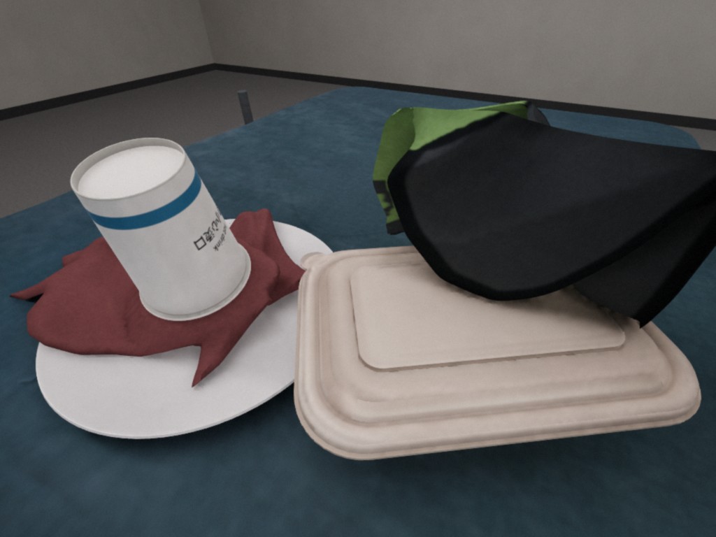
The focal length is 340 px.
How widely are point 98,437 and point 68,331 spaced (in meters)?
0.07

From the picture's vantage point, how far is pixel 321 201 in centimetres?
37.9

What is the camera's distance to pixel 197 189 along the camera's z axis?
0.563 ft

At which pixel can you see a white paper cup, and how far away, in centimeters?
[156,194], 15.1 centimeters

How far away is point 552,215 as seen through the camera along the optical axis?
0.13m

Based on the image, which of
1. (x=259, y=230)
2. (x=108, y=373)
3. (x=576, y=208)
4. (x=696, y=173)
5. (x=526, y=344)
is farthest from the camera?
(x=259, y=230)

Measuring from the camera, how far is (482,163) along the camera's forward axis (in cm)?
13.2

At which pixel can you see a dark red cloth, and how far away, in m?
(95,306), 0.233 m

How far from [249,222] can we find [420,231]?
0.587ft

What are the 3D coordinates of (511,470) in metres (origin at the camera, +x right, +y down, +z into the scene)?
(0.078, 0.102, 0.170)

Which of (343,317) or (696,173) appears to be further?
(343,317)

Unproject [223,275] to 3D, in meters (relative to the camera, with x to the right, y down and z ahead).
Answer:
(-0.081, 0.004, 0.201)

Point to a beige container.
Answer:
(439, 449)

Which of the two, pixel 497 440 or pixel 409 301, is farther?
pixel 409 301

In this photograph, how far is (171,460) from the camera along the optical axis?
17.4 centimetres

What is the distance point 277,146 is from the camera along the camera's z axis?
1.662 ft

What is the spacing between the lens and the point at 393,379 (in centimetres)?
13.7

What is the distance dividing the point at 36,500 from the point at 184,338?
9.5 centimetres

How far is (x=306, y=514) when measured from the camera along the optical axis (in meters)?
0.16

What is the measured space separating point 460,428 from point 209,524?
0.406ft
